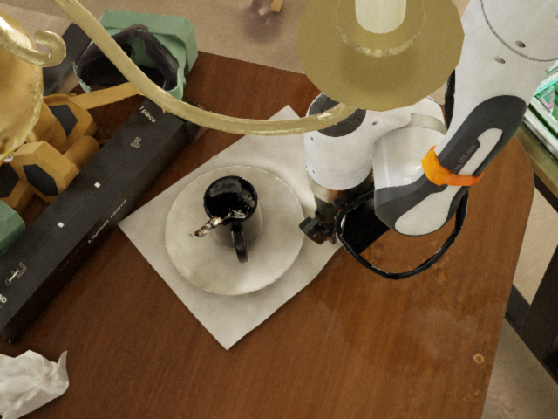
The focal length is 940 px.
(1) Tell me how far into the scene the silver cutlery near [222, 215] sits, measured from the camera. Report lengths in feet. Leave out the unit.
Solution: 4.5
(2) Give the depth of the long black box near [82, 229] relative to the camera. Report lengths in feet. Leave out the unit.
Solution: 4.8
(3) What's the as-the-crow-flies distance from the long black box near [82, 229] to the silver cutlery near [222, 215] in feet? Leave out the unit.
Solution: 0.8
(4) i need the depth for pixel [224, 237]
Report lengths in feet. Leave out the unit.
Solution: 4.7
(5) Of the two, pixel [274, 65] and pixel [385, 328], which is closest to the camera?
Solution: pixel [385, 328]
